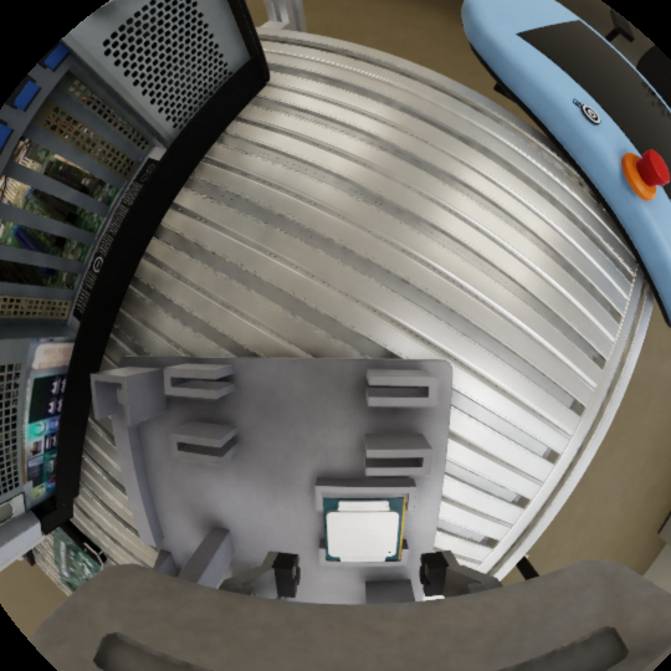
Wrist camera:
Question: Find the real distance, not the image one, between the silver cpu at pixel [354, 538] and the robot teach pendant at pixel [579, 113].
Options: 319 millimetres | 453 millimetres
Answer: 319 millimetres

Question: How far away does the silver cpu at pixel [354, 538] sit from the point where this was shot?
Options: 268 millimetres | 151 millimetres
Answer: 151 millimetres

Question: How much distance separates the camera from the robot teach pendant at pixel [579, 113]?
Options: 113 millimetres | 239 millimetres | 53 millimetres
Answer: 113 millimetres

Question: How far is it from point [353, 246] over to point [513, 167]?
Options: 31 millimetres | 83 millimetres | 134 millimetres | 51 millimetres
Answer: 134 millimetres

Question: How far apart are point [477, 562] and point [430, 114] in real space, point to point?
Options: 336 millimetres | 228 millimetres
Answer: 336 millimetres

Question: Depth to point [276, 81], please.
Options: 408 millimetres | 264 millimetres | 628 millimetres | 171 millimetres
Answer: 171 millimetres

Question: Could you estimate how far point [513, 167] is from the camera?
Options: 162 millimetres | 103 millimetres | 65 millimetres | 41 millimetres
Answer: 162 millimetres

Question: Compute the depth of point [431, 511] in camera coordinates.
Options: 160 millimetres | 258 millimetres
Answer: 160 millimetres

